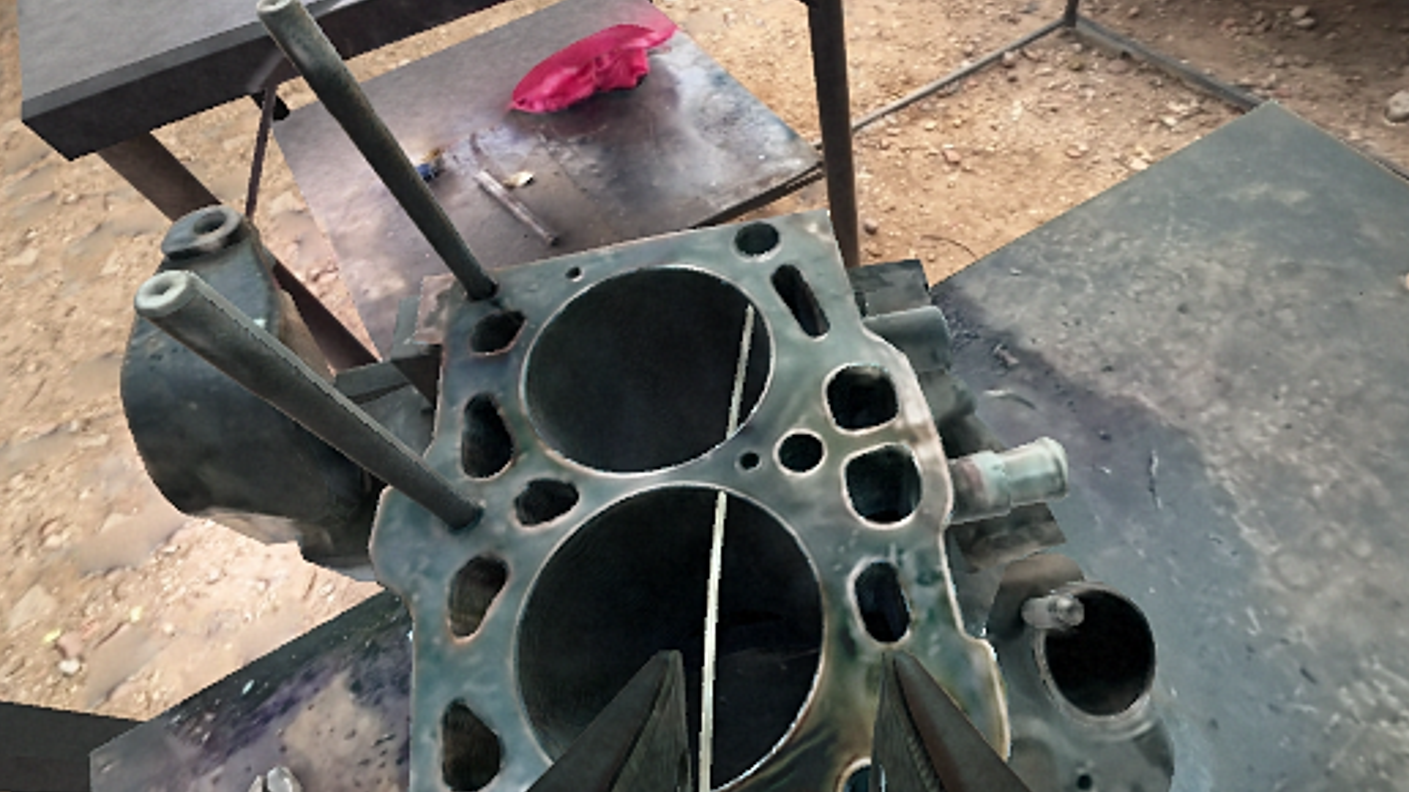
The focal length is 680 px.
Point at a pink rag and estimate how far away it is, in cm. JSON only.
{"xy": [552, 80], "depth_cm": 147.6}
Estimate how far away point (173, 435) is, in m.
0.235
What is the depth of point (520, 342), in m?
0.213
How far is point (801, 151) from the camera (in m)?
1.377
